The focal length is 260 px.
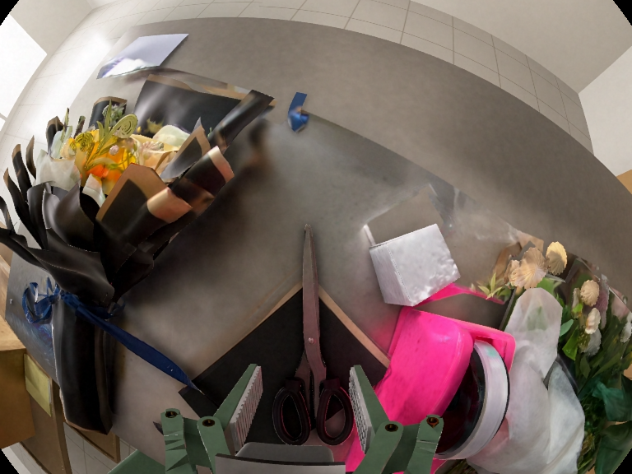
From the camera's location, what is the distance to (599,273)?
0.227 meters

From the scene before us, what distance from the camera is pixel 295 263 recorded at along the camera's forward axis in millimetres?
232

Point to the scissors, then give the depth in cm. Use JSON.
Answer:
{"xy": [310, 354], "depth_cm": 20.9}

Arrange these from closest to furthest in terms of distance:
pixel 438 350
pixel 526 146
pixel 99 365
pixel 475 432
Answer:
pixel 475 432 → pixel 438 350 → pixel 99 365 → pixel 526 146

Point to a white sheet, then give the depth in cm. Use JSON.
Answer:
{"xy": [158, 52], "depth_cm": 27.2}

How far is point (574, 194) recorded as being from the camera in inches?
9.77

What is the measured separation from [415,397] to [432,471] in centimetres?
9.9

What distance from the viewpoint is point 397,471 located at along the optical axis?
8.4 centimetres

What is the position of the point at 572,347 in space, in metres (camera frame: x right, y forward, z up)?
(0.261, 0.157, -0.113)

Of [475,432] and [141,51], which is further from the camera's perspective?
[141,51]

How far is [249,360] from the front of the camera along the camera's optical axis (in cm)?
21.4

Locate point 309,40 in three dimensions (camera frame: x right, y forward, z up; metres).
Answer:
(-0.009, 0.283, 0.264)

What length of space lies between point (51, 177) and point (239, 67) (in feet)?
0.817

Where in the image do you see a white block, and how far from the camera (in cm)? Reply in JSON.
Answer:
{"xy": [409, 273], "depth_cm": 17.9}

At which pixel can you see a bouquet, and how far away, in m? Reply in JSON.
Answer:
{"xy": [128, 192], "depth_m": 0.121}

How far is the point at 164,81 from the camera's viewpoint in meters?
0.242

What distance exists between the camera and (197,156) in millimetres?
149

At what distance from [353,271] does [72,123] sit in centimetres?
48.8

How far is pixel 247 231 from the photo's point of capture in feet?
0.777

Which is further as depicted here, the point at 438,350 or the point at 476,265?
the point at 476,265

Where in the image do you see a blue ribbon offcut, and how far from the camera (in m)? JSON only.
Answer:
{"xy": [298, 101], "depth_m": 0.261}

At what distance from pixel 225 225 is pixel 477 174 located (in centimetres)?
27.3
